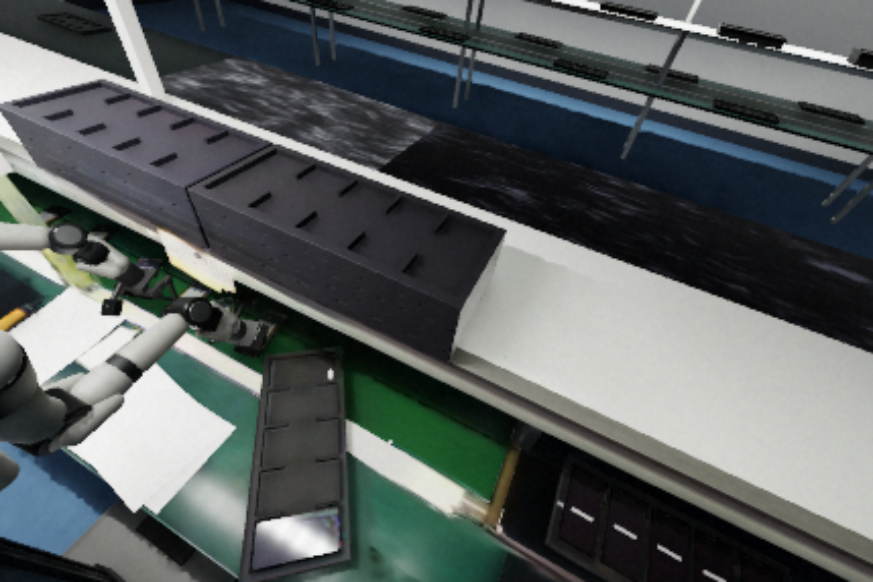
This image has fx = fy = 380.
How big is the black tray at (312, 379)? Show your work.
Real size ≈ 49.4 cm
Edges: (285, 352), (295, 575)
Apparent size = √((295 − 285)² + (575 − 352)²) = 223 px
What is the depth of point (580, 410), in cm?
56.7
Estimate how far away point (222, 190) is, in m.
0.641
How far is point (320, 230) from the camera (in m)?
0.597
